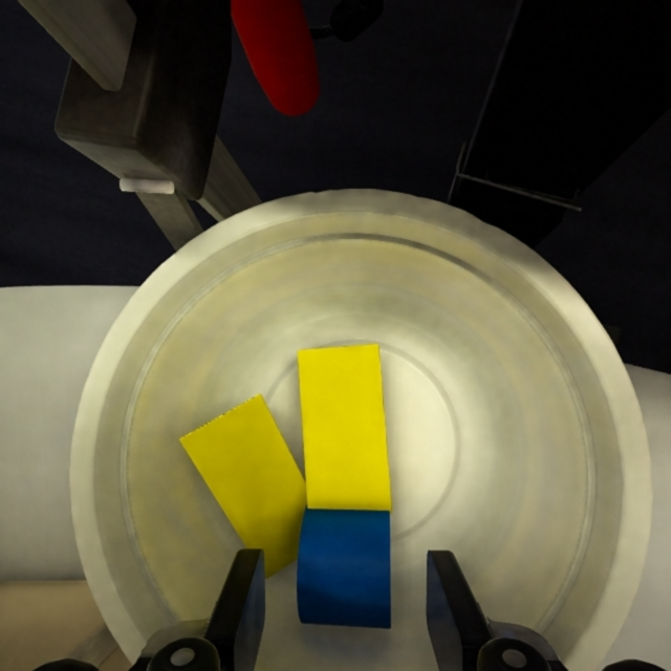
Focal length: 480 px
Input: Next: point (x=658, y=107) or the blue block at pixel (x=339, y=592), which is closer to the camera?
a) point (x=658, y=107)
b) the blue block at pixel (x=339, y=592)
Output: b)
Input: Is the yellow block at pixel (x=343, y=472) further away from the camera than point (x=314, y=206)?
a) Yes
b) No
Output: a)
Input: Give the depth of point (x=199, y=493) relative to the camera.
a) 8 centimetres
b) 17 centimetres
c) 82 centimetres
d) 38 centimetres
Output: b)
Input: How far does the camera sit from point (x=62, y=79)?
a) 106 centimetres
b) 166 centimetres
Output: a)
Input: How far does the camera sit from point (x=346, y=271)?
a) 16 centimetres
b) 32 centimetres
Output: a)
